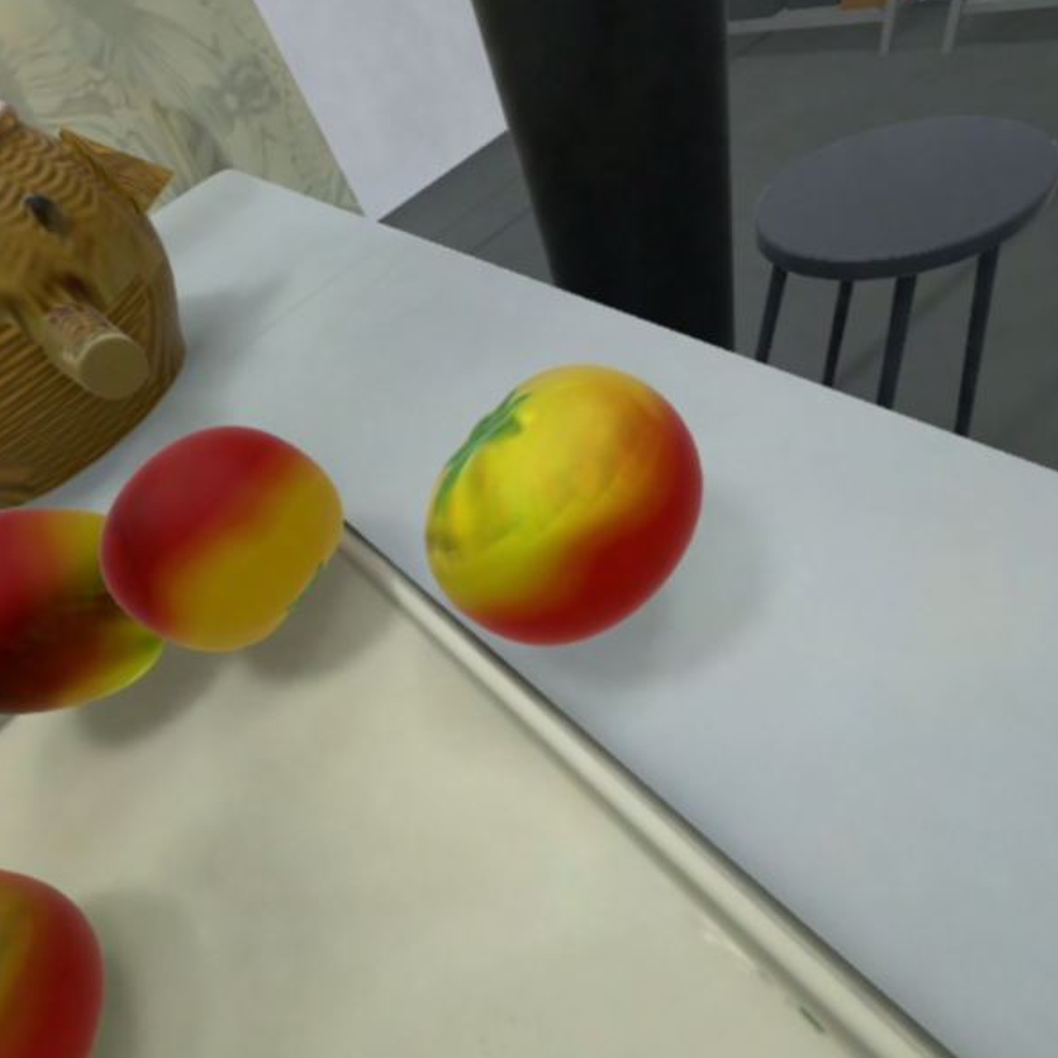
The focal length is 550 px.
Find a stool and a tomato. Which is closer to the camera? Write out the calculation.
Stool: pixel (955, 162), depth ≈ 65.9 cm
Tomato: pixel (244, 567), depth ≈ 14.7 cm
Comparison: 14.7 < 65.9
Closer: tomato
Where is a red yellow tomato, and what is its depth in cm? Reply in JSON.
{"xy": [40, 590], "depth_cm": 15.7}
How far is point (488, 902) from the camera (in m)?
0.12
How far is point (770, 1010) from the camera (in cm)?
9.8
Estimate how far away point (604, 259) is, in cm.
34.9
